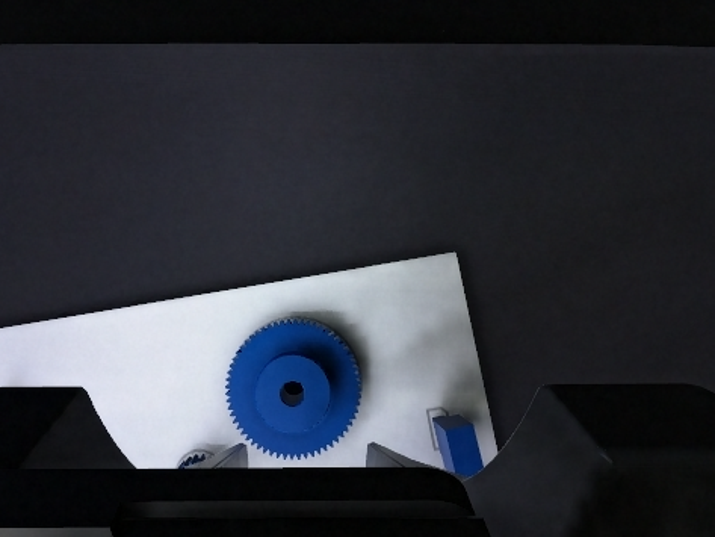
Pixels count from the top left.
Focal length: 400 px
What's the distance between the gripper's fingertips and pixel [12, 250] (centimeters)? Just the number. 18.0
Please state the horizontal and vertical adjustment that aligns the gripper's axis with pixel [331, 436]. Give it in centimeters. 1.1 right, 2.2 down
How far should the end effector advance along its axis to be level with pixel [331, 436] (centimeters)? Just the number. 2.7
